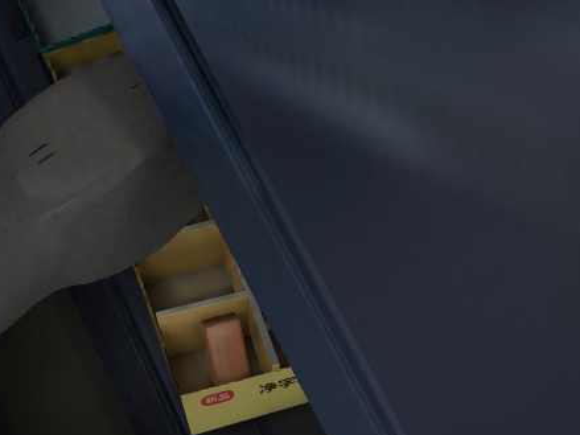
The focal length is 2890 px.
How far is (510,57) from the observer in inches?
67.45

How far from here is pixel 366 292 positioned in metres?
1.65

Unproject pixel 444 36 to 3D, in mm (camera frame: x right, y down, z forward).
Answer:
(92, -108, 1719)

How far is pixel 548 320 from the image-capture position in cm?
164.2

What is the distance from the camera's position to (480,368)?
162.9cm

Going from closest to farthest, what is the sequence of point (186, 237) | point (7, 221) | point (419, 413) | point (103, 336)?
point (419, 413) < point (7, 221) < point (186, 237) < point (103, 336)

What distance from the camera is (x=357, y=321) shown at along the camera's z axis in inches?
64.59

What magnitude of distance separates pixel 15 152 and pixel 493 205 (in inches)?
11.64

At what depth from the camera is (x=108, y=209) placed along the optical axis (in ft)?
5.71

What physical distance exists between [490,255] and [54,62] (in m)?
0.51

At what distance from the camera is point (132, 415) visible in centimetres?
238.3

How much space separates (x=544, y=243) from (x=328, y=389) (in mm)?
151

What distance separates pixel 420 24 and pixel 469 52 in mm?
34

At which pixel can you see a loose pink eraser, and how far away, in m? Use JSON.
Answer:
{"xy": [222, 369], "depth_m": 1.950}

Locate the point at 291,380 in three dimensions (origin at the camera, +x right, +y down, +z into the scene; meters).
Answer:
(0.001, 0.109, 1.934)

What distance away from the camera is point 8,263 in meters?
1.72

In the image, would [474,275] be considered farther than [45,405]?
No

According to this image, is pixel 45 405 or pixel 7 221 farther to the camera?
pixel 45 405
